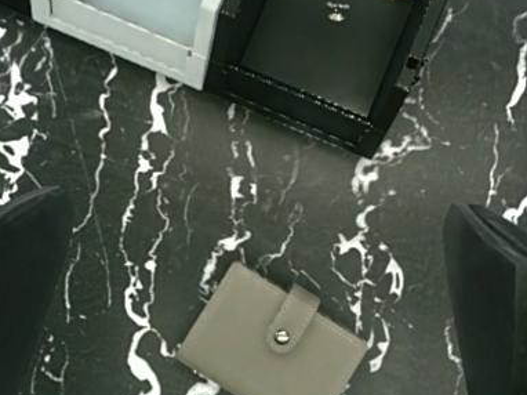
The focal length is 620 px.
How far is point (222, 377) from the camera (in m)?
0.41
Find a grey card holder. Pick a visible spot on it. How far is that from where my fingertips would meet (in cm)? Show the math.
Where the fingertips would meet: at (268, 185), depth ≈ 14.5 cm
Grey card holder: at (251, 311), depth ≈ 40.9 cm
Forward = object depth − fingertip depth = 40.9 − 14.5 = 26.4 cm
Right of the fingertips ≈ -2.7 cm
Down from the fingertips ≈ 9.3 cm
Straight-line distance = √(forward² + right² + down²) = √(26.4² + (-2.7)² + 9.3²) = 28.1 cm
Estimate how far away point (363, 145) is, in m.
0.40
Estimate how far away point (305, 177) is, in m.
0.44
